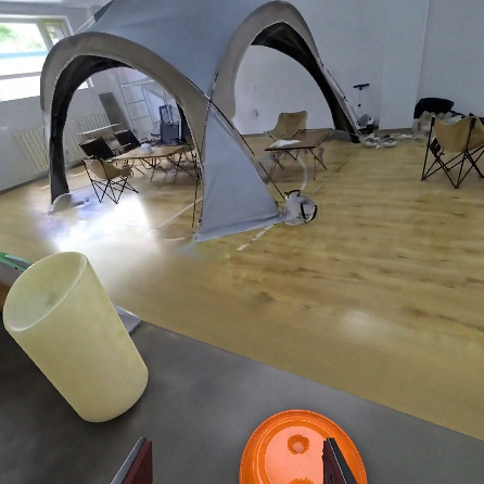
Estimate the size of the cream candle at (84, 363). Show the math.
Actual size ≈ 15.6 cm
Endpoints: (31, 265), (114, 417)
Size in pixels = √((114 - 31)² + (417 - 265)²) = 173 px
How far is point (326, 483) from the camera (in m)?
0.138
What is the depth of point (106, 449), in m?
0.253
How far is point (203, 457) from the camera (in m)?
0.236
